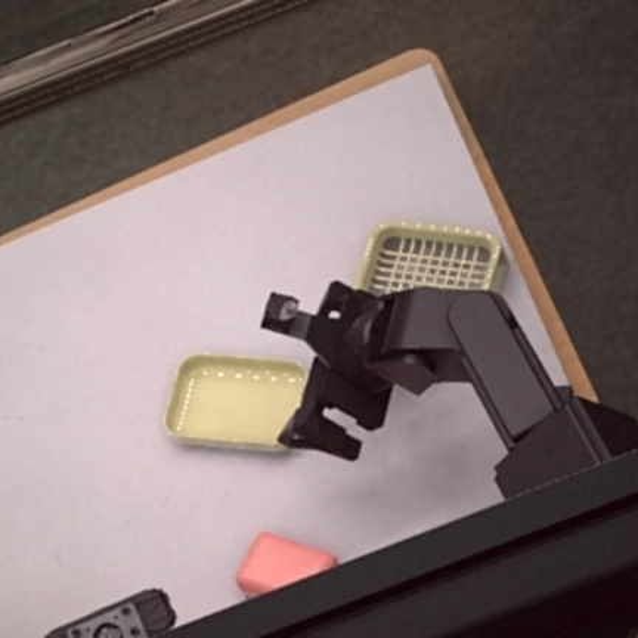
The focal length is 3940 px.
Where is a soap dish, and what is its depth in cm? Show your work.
Pixel: (365, 276)
Edges: (362, 255), (509, 259)
Size in the image = sqrt((509 - 362)**2 + (259 - 255)**2) = 147 px
True size ~ 12.9 cm
Distance = focal length * true size / size in the image = 3940 * 12.9 / 147 = 345.8 cm
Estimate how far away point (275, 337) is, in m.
3.468
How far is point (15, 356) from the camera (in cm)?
353.3
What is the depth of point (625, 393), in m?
4.101
